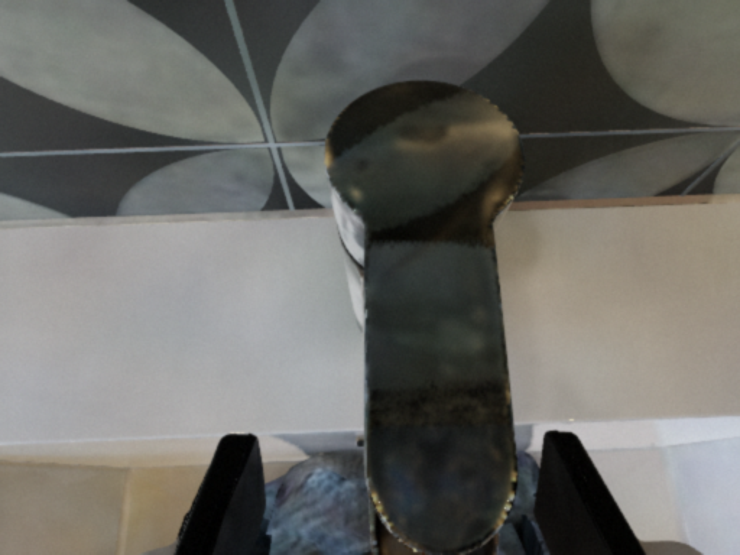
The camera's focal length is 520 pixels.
Is the faucet handle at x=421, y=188 inside 3 in of the manipulator's finger tips? Return a boolean.
=> True
Is the point at x=33, y=46 positioned less than 3 in from the arm's fingertips? Return a boolean.
=> False
For the next grasp on the point at x=321, y=542, shift left or shift right?
=> Left
How far sideways must you move the gripper to be aligned with the point at x=93, y=369? Measure in inches.
=> 5.9 in left
If the end effector travels 6 in straight along where it's pointed, does it stop short of the point at x=321, y=542? Return a boolean.
=> False
on the wrist cam picture how far up or down is the point at x=321, y=542 from where the fingers aim
Measure in inches.
=> 6.2 in down
